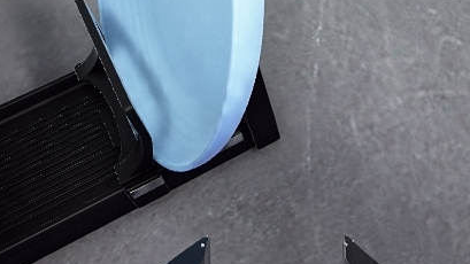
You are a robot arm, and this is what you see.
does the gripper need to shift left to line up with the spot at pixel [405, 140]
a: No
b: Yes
a: No

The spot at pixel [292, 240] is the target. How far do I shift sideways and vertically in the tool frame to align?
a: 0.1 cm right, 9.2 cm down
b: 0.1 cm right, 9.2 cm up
a: 0.1 cm right, 9.2 cm down

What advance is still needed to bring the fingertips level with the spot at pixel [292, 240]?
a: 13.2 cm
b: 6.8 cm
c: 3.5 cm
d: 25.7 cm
a: 13.2 cm

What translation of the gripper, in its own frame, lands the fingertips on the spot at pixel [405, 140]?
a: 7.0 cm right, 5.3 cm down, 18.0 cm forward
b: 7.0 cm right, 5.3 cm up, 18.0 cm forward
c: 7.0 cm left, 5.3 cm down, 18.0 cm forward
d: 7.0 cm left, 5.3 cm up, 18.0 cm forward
a: 7.0 cm right, 5.3 cm down, 18.0 cm forward

